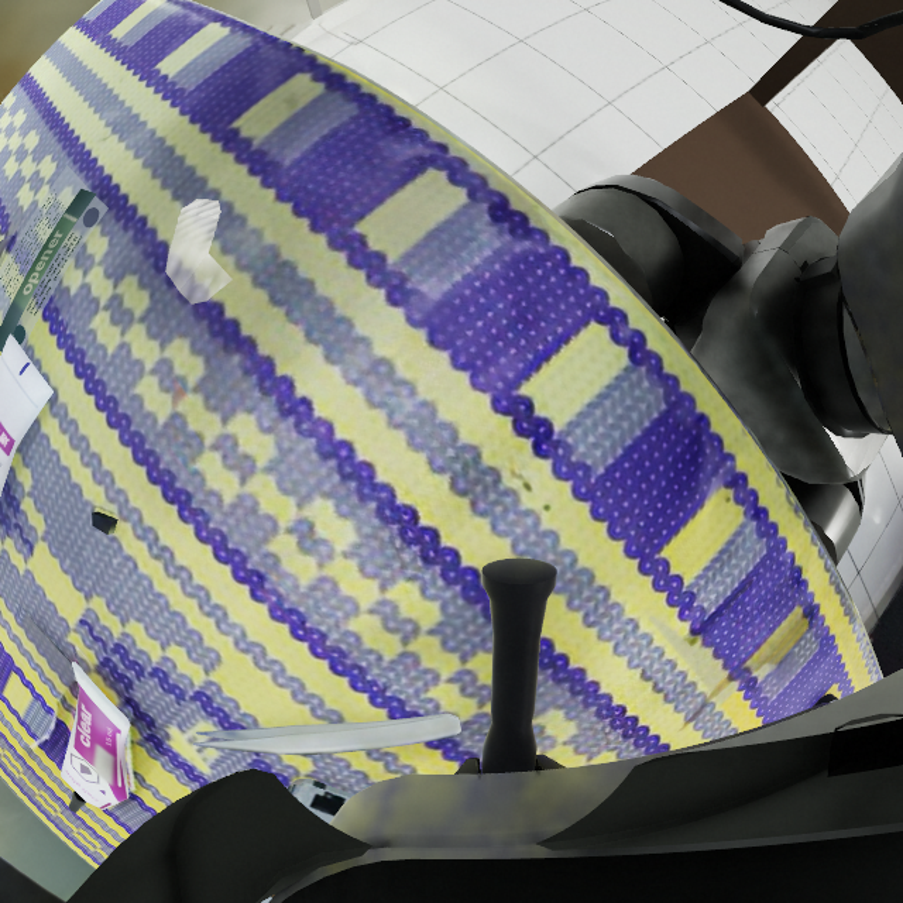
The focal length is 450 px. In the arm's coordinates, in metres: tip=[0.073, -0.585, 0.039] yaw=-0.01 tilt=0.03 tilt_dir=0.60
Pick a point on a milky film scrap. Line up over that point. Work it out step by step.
Milky film scrap: at (191, 258)
Spot straight below the gripper: (489, 680)
Gap right in the image ≈ -0.107 m
Gap up in the image ≈ 0.151 m
Image right, in the arm's axes = (cos(yaw), sin(yaw)) = (cos(-0.01), sin(-0.01)) = (1.000, -0.010)
Image up, in the arm's axes = (-sin(yaw), cos(yaw)) = (0.010, 1.000)
Move = gap right × image right + gap up × image up = -0.107 × (1.000, -0.010) + 0.151 × (0.010, 1.000) = (-0.105, 0.152) m
Goal = tip + move = (0.073, -0.585) + (-0.105, 0.152) = (-0.032, -0.433) m
Distance to move = √((-0.105)² + 0.152²) = 0.185 m
Lined up before moving (within 0.02 m)? 0.185 ≥ 0.02, so no
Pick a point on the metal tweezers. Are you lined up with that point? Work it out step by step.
Metal tweezers: at (299, 741)
Spot straight below the gripper: (489, 680)
Gap right in the image ≈ -0.073 m
Gap up in the image ≈ -0.030 m
Image right, in the arm's axes = (cos(yaw), sin(yaw)) = (cos(-0.01), sin(-0.01)) = (1.000, -0.010)
Image up, in the arm's axes = (-sin(yaw), cos(yaw)) = (0.010, 1.000)
Move = gap right × image right + gap up × image up = -0.073 × (1.000, -0.010) + (-0.030) × (0.010, 1.000) = (-0.073, -0.029) m
Goal = tip + move = (0.073, -0.585) + (-0.073, -0.029) = (0.000, -0.614) m
Distance to move = √((-0.073)² + (-0.029)²) = 0.079 m
Lined up (within 0.02 m)? 0.079 ≥ 0.02, so no
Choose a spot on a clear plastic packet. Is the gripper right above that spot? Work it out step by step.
Clear plastic packet: at (81, 215)
Spot straight below the gripper: (489, 680)
Gap right in the image ≈ -0.173 m
Gap up in the image ≈ 0.184 m
Image right, in the arm's axes = (cos(yaw), sin(yaw)) = (cos(-0.01), sin(-0.01)) = (1.000, -0.010)
Image up, in the arm's axes = (-sin(yaw), cos(yaw)) = (0.010, 1.000)
Move = gap right × image right + gap up × image up = -0.173 × (1.000, -0.010) + 0.184 × (0.010, 1.000) = (-0.171, 0.186) m
Goal = tip + move = (0.073, -0.585) + (-0.171, 0.186) = (-0.098, -0.399) m
Distance to move = √((-0.171)² + 0.186²) = 0.253 m
Lined up (within 0.02 m)? 0.253 ≥ 0.02, so no
